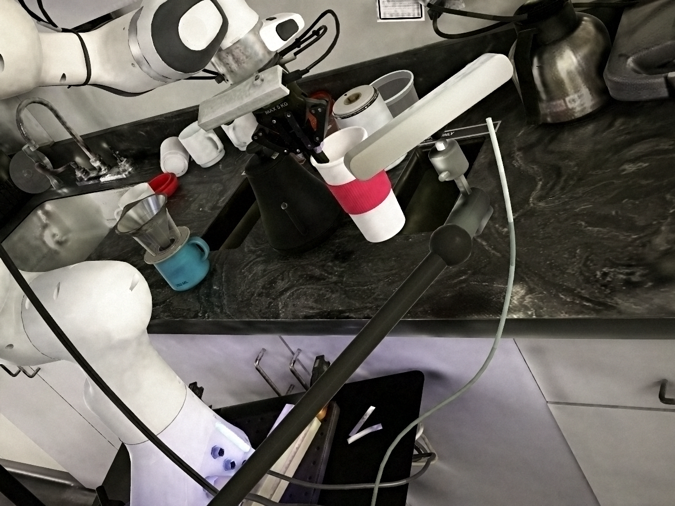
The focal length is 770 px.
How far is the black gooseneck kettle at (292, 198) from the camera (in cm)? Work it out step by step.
Real size ≈ 15.7 cm
Opposite edges: (276, 164), (316, 247)
Apparent size = √((316 - 276)² + (247 - 164)²) = 92 px
Depth = focal length · real size / apparent size = 770 · 15.7 / 92 = 131.4 cm
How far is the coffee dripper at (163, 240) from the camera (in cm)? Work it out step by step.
Real size ≈ 5.9 cm
Opposite edges: (154, 227), (173, 254)
Apparent size = √((173 - 154)² + (254 - 227)²) = 33 px
Depth = focal length · real size / apparent size = 770 · 5.9 / 33 = 137.7 cm
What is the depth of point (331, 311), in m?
1.168
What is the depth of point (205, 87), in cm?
184.6
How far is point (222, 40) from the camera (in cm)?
95.5
